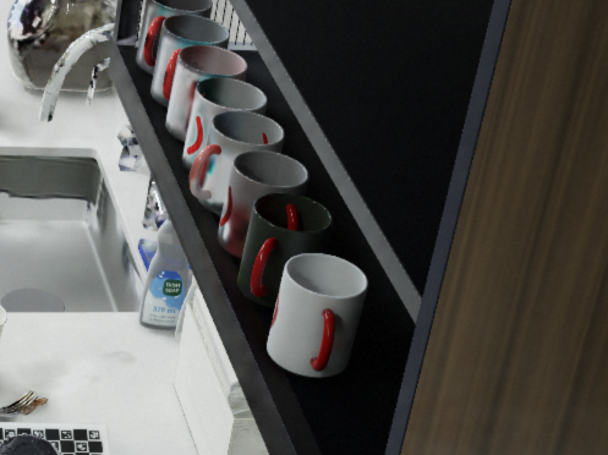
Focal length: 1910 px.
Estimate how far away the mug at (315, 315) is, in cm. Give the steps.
Real span ≈ 12.2 cm
Edge pixels: (301, 375), (331, 255)
Apparent span = √((331 − 301)² + (375 − 255)²) = 124 px
Depth = focal length × real span ÷ apparent span = 1910 × 12.2 ÷ 124 = 187.9 cm
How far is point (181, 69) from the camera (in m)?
2.198
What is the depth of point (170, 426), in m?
2.874
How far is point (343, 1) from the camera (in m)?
1.932
